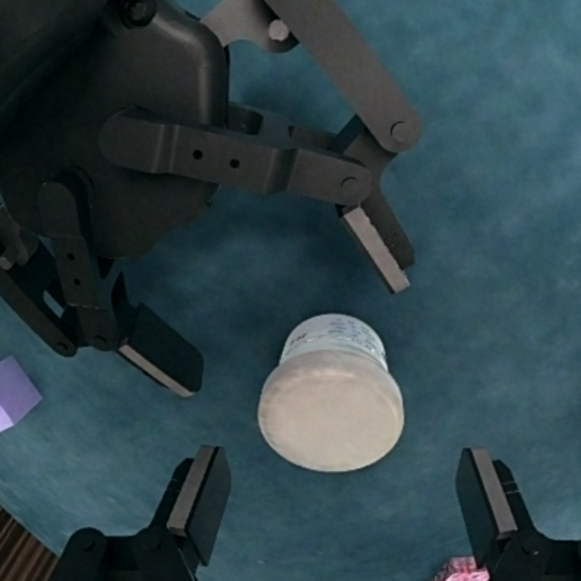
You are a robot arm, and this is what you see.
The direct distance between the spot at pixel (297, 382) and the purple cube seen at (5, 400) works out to 20.7 centimetres.
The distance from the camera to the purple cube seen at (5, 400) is 20.7 centimetres.
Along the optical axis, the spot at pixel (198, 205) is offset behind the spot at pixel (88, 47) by 3.2 centimetres.
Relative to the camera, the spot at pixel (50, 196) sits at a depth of 8.7 centimetres.
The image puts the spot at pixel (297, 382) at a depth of 13.4 centimetres.
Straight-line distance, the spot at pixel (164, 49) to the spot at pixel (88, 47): 1.9 centimetres.
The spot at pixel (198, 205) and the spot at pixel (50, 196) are 4.0 centimetres apart.
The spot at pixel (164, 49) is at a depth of 7.5 centimetres.
